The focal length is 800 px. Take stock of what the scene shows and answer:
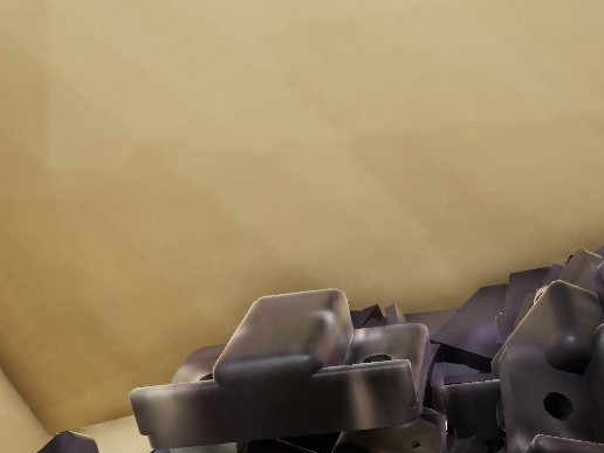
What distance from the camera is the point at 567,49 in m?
0.089

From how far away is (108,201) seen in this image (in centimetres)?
10.2

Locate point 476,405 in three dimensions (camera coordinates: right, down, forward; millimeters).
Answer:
(20, 21, 92)

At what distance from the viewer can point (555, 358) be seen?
3.22 inches

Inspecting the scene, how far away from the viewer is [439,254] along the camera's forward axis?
0.354 feet

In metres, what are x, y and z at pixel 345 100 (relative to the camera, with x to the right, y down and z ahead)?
(0.005, -0.015, 0.093)

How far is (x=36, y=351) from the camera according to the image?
0.117 meters

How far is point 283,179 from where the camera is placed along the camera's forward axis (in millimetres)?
100

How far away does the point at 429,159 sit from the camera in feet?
0.323

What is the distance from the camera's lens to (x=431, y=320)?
4.26 inches

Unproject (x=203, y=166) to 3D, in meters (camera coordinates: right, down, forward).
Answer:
(-0.011, -0.007, 0.099)

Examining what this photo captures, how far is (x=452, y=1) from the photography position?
86 millimetres
